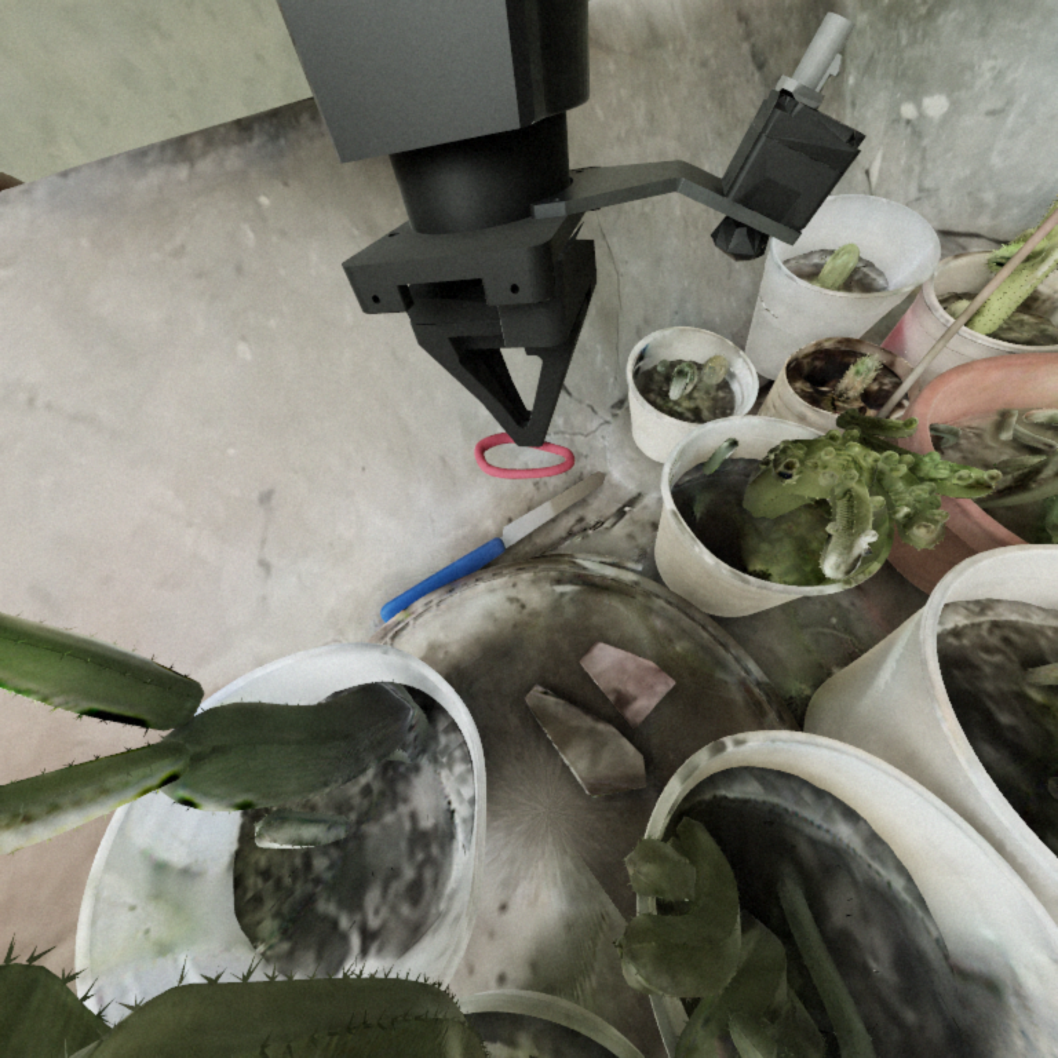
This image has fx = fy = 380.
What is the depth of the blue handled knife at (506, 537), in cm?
28.8
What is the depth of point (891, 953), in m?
0.123
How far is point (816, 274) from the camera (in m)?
0.313
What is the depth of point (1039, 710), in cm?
14.8
